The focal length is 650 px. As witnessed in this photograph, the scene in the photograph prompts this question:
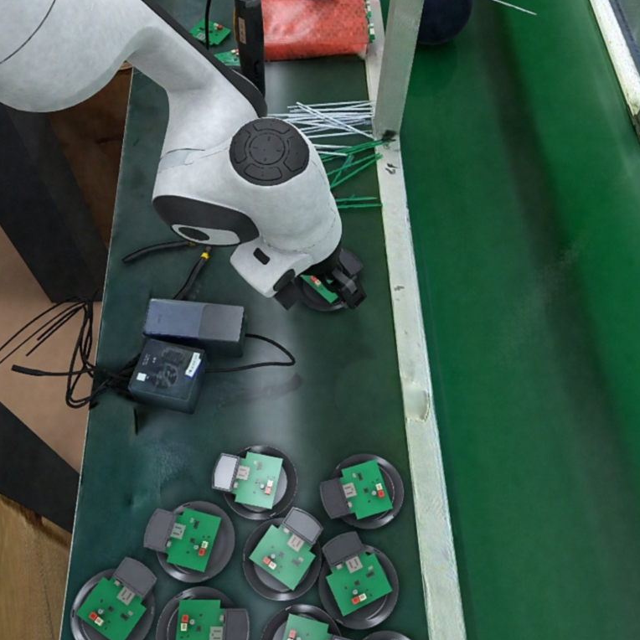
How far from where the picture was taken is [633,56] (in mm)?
1165

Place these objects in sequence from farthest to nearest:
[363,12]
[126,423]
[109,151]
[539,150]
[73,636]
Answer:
[109,151]
[363,12]
[539,150]
[126,423]
[73,636]

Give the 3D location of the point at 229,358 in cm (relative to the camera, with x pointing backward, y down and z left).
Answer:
(-85.8, 5.0, 11.9)

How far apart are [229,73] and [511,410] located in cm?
53.1

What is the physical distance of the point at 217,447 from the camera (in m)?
0.800

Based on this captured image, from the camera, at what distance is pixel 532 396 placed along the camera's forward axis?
850mm

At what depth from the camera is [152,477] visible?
0.781m

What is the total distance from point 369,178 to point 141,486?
1.840 feet

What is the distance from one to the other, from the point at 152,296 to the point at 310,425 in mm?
288

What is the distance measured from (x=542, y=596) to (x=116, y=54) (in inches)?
27.39

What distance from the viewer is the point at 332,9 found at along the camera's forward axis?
1.126 metres

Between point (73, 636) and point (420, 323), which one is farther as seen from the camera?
point (420, 323)

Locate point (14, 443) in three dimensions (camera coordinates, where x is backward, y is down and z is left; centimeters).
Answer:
(-113.2, 21.5, 53.1)

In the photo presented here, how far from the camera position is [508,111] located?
1095 mm

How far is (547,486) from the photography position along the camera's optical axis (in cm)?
79.4

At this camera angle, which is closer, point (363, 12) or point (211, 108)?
point (211, 108)

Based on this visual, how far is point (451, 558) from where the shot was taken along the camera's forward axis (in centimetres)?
74.2
